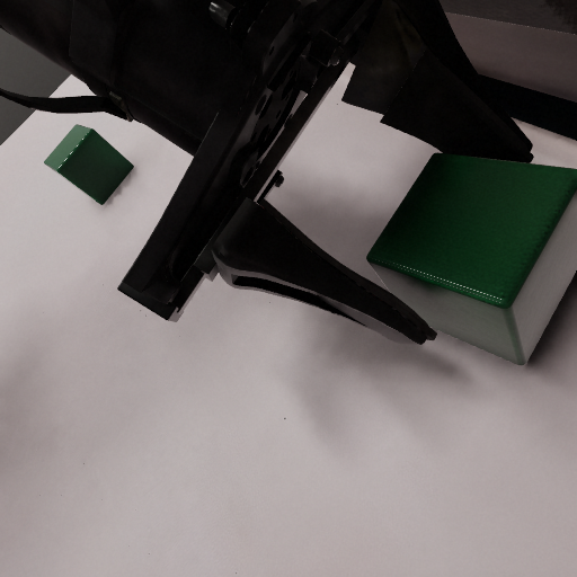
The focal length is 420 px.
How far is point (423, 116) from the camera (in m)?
0.161
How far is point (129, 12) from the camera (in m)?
0.114
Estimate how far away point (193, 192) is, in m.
0.123
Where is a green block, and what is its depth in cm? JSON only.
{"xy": [462, 236], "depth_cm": 12.9}
